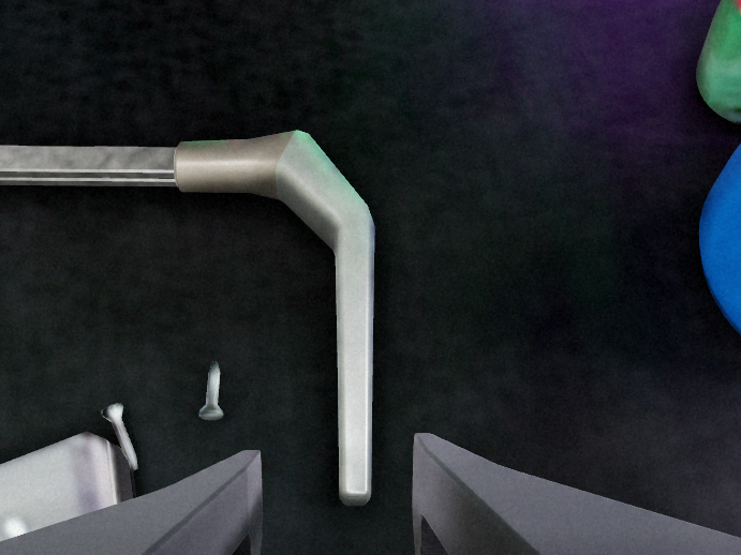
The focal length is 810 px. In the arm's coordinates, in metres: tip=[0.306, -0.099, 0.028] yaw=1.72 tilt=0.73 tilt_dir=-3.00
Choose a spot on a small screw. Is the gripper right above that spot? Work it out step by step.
Small screw: at (114, 415)
Going straight down, the gripper lands at: (339, 524)
Gap right in the image ≈ -0.050 m
Gap up in the image ≈ 0.023 m
Image right, in the arm's axes = (cos(yaw), sin(yaw)) = (cos(1.72), sin(1.72)) = (-0.149, 0.989)
Image up, in the arm's axes = (-sin(yaw), cos(yaw)) = (-0.989, -0.149)
Move = gap right × image right + gap up × image up = -0.050 × (-0.149, 0.989) + 0.023 × (-0.989, -0.149) = (-0.015, -0.053) m
Target = tip + move = (0.306, -0.099) + (-0.015, -0.053) = (0.291, -0.152) m
Length of the move = √((-0.015)² + (-0.053)²) = 0.055 m
Lined up (within 0.02 m)? 0.055 ≥ 0.02, so no
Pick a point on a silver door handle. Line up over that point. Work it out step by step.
Silver door handle: at (313, 201)
Going straight down, the gripper lands at: (339, 524)
Gap right in the image ≈ -0.007 m
Gap up in the image ≈ 0.070 m
Image right, in the arm's axes = (cos(yaw), sin(yaw)) = (cos(1.72), sin(1.72)) = (-0.149, 0.989)
Image up, in the arm's axes = (-sin(yaw), cos(yaw)) = (-0.989, -0.149)
Move = gap right × image right + gap up × image up = -0.007 × (-0.149, 0.989) + 0.070 × (-0.989, -0.149) = (-0.068, -0.017) m
Target = tip + move = (0.306, -0.099) + (-0.068, -0.017) = (0.238, -0.116) m
Length of the move = √((-0.068)² + (-0.017)²) = 0.070 m
Lined up to begin with (within 0.02 m)? 0.070 ≥ 0.02, so no
